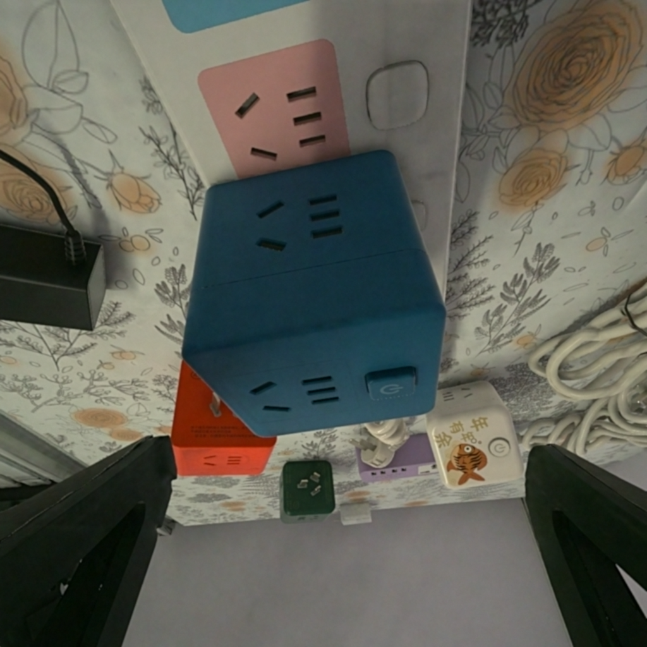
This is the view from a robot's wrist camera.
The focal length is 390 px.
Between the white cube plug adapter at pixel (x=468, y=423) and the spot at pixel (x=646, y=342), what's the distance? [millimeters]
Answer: About 111 mm
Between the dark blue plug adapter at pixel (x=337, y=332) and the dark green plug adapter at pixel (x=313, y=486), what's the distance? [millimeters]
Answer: About 392 mm
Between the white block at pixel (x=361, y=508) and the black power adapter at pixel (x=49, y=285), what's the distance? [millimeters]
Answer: About 622 mm
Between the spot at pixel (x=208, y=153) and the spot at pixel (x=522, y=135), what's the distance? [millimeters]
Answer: About 115 mm
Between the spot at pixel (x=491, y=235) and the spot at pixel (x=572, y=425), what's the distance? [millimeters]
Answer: About 308 mm
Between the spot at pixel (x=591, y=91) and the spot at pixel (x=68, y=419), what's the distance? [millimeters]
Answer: About 380 mm
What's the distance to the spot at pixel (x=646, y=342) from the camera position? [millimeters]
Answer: About 218 mm
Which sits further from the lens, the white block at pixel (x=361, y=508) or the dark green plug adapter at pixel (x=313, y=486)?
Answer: The white block
